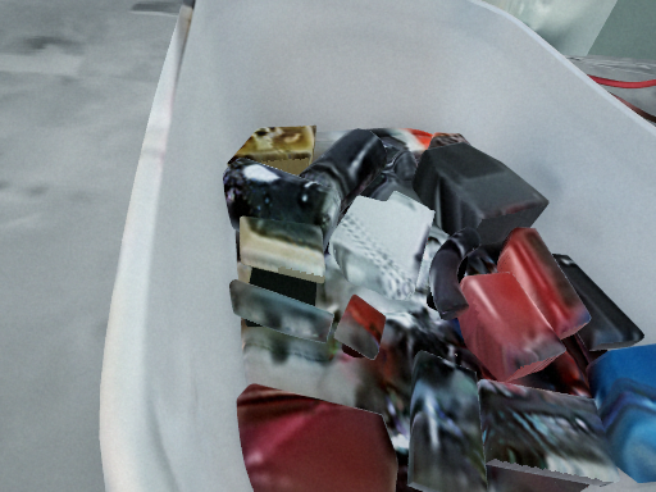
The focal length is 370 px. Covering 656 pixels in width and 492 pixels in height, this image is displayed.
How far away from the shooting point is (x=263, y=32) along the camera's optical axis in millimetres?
141

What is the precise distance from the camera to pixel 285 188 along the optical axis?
113mm

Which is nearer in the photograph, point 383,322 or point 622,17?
point 383,322

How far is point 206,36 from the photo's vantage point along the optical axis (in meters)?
0.115

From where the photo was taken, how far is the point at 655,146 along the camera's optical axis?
101 millimetres

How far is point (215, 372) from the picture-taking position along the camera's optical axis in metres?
0.065

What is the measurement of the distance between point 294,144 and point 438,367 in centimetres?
9.4

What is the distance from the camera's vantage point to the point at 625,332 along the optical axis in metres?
0.104

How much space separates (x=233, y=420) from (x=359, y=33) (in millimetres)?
146

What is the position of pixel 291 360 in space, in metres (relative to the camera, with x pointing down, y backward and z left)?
(0.029, -0.096, 0.009)

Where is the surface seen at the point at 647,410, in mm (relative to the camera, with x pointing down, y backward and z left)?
(36, -82, -70)

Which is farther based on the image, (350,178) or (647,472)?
(350,178)

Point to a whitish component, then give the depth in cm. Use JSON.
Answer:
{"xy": [374, 259], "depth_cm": 11.1}

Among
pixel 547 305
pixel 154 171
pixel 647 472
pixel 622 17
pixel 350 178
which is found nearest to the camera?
pixel 154 171

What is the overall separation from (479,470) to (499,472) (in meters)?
0.018

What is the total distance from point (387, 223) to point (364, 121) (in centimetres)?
7.8

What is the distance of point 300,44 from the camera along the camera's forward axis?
5.82 inches

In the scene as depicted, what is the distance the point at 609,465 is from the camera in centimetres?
8.1
